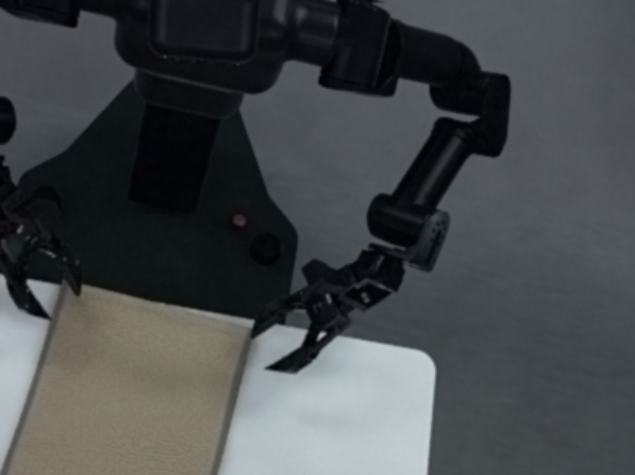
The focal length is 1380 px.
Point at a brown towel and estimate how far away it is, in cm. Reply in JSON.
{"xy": [150, 415], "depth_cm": 229.7}
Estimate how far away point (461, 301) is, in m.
3.43
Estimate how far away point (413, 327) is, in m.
3.37
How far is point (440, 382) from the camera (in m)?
3.33
